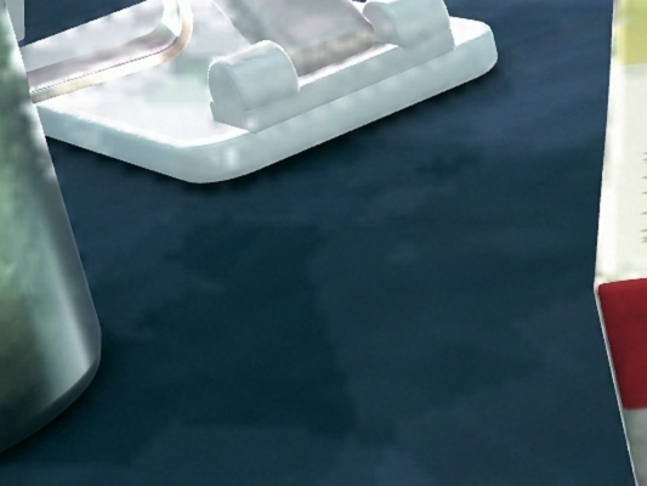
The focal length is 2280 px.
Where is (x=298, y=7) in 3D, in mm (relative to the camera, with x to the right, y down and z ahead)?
(-4, -41, 397)

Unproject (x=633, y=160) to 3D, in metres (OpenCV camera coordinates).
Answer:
(0.025, -0.007, 0.187)

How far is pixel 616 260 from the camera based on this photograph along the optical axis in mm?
167

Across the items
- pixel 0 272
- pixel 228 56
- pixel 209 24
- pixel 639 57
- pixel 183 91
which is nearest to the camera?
pixel 639 57

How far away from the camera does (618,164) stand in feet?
0.613

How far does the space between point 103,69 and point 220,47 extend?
13.1 cm

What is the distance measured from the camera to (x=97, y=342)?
12.51 inches

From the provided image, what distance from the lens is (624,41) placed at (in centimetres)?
21.9

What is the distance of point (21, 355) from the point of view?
299 mm

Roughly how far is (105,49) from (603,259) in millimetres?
164

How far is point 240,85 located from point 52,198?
0.256ft

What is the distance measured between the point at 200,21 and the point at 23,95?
0.533 ft

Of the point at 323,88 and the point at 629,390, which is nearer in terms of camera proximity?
the point at 629,390

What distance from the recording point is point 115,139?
40.7 centimetres

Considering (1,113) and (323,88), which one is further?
(323,88)

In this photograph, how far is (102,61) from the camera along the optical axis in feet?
1.034

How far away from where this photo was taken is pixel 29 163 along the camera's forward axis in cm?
30.3

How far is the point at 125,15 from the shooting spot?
48.6 cm

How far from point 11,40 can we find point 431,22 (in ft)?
0.365

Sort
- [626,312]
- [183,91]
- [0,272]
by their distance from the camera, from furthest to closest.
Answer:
[183,91] → [0,272] → [626,312]

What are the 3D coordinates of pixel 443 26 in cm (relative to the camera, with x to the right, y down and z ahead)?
(2.1, -3.8, 39.9)

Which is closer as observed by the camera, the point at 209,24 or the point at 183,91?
the point at 183,91
